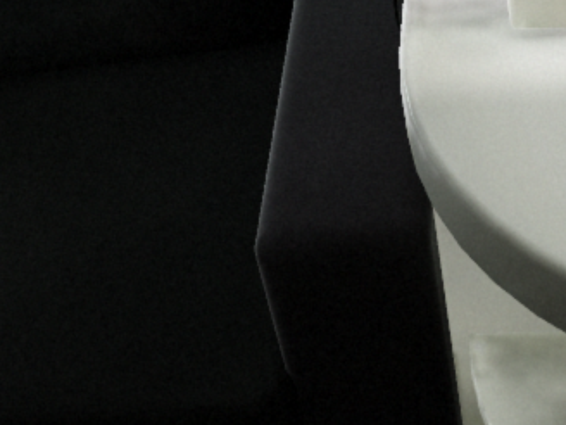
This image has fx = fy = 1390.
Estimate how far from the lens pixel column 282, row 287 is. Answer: Approximately 1.36 metres
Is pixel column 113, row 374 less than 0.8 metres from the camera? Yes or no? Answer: No
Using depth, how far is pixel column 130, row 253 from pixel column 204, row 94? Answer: Approximately 0.29 metres
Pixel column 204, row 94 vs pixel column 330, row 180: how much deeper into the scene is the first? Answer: Approximately 0.44 metres
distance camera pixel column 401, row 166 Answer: Approximately 1.37 metres
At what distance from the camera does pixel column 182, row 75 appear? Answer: Approximately 1.86 metres
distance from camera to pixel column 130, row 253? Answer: Approximately 1.63 metres
